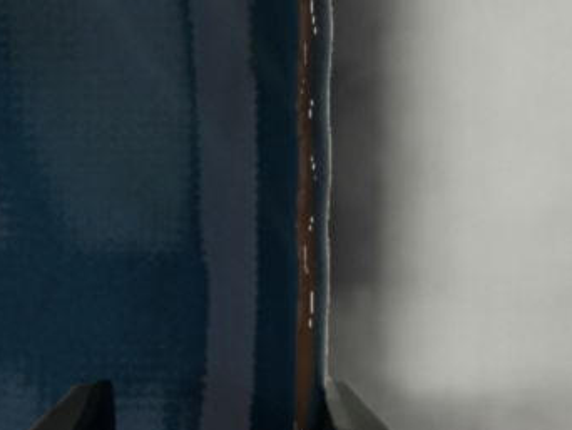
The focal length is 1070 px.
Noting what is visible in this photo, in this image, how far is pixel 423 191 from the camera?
0.492 feet

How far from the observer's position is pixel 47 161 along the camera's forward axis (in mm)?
175

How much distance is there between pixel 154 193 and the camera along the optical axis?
0.541 feet

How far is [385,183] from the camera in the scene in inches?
6.01

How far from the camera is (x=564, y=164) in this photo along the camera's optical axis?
0.139 meters

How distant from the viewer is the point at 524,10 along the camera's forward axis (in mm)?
135

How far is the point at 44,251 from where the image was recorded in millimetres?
182

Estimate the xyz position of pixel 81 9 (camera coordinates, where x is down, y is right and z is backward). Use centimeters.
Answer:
(-3.1, -3.1, -16.2)

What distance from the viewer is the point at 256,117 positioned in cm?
14.6

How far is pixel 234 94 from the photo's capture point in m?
0.149

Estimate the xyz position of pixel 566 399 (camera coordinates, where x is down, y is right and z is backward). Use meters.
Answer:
(0.025, 0.038, -0.148)
